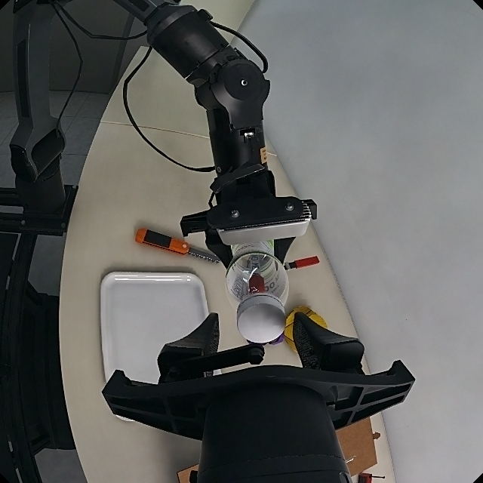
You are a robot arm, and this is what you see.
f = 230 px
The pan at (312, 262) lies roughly 421 mm from the fingertips.
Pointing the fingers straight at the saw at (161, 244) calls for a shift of 171 mm to the left and 1 mm up.
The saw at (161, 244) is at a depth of 442 mm.
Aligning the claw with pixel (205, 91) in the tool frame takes 46 mm to the left and 201 mm up.
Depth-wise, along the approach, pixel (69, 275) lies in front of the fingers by 157 mm.
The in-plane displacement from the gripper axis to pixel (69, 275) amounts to 323 mm to the left and 30 mm down.
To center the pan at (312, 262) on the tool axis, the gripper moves 168 mm to the right and 68 mm down.
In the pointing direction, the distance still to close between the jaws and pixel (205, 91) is 55 mm.
